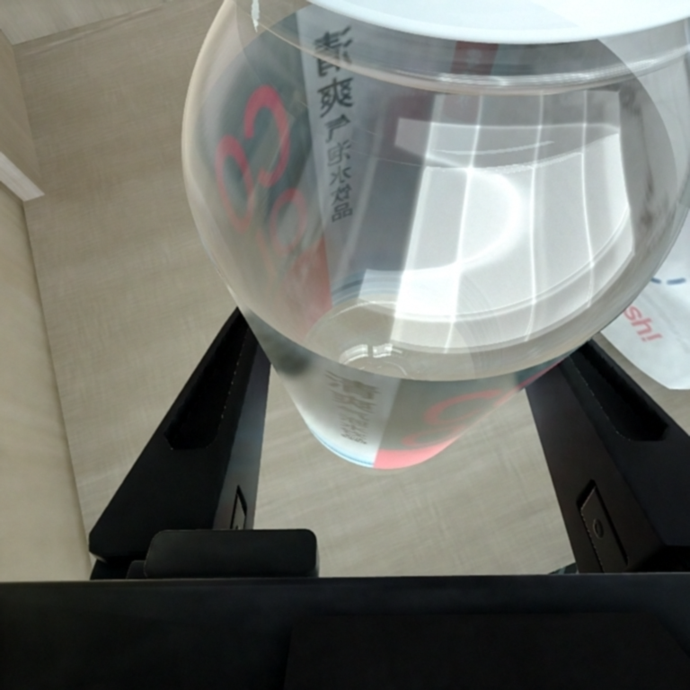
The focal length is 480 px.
**Which is nearer to the camera, would you say: the point at (630, 477) or the point at (624, 650)?**
The point at (624, 650).

**Guess how far the point at (509, 508) is from the lens. In centimetres, please.**
26.7 centimeters.

**Depth of the point at (552, 496) from the viewer (centimetres)?**
26.9 centimeters.

**Which is farther out, the point at (625, 551) or the point at (298, 526)?**
The point at (298, 526).

**Is the separation between the point at (331, 472) and the camera under 20 centimeters? Reply YES or NO.**
NO.

